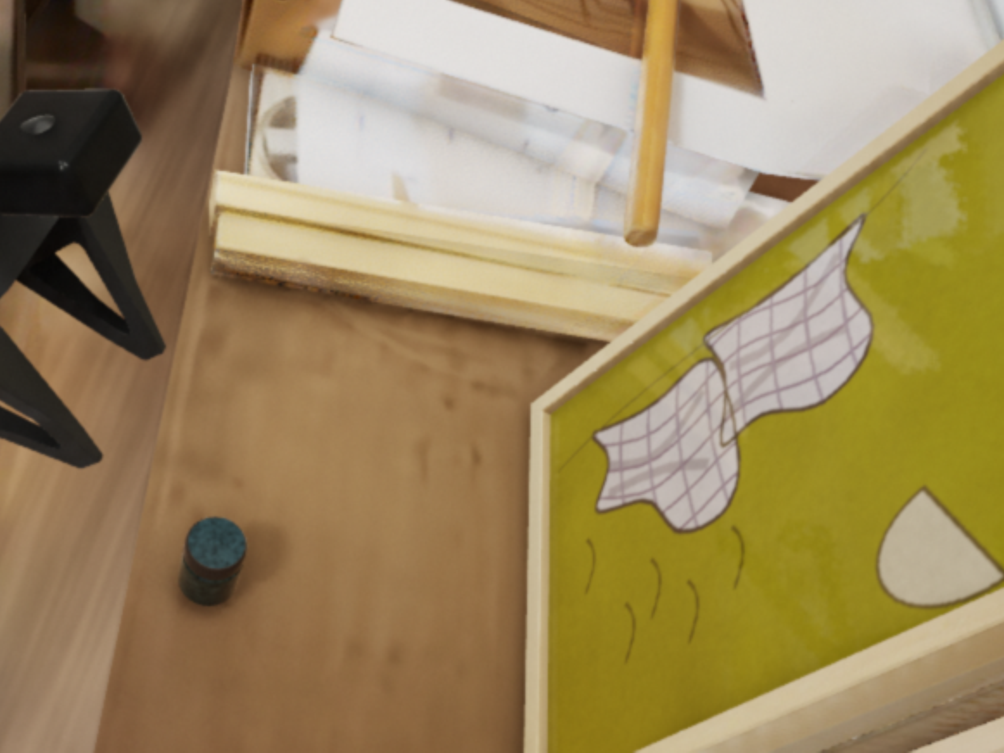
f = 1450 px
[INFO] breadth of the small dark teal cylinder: 2.6 cm
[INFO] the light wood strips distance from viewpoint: 73.2 cm
